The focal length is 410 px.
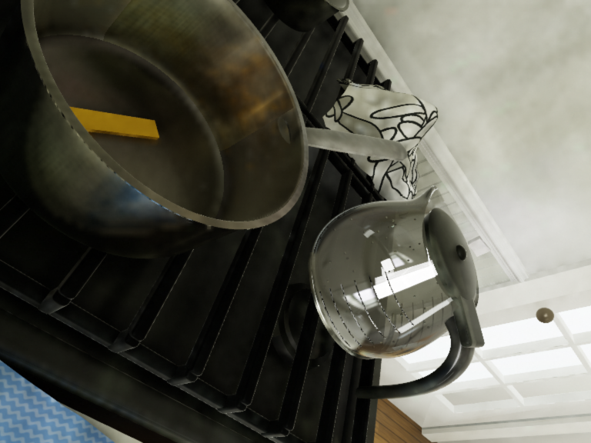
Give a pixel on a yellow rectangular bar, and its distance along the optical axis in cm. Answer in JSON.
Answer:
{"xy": [105, 124], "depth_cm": 30.1}

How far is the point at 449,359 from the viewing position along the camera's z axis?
349mm

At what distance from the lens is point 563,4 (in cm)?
73.6

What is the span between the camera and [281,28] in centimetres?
64.2

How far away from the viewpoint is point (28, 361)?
25.9 centimetres

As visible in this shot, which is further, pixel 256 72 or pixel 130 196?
pixel 256 72

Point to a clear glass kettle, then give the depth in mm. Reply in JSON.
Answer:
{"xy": [404, 288], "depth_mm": 346}

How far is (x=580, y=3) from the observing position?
2.384 feet

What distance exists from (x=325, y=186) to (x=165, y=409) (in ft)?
1.175

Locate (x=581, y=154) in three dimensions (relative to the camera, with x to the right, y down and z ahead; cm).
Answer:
(67.5, -15.9, 92.1)

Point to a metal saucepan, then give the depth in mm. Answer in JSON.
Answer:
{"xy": [201, 171], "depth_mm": 359}

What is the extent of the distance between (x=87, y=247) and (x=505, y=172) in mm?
984

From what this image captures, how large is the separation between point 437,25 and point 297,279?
2.134 feet

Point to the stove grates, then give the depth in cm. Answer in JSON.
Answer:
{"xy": [31, 289], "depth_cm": 26.1}

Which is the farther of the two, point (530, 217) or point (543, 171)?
point (530, 217)

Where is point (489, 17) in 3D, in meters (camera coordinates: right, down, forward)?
(0.381, -0.403, 0.784)

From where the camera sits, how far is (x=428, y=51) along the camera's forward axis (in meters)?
0.859

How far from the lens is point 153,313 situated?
0.288 metres

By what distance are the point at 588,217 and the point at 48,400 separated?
120.8 centimetres

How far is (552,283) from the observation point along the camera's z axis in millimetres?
1195

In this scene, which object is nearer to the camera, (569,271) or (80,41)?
(80,41)
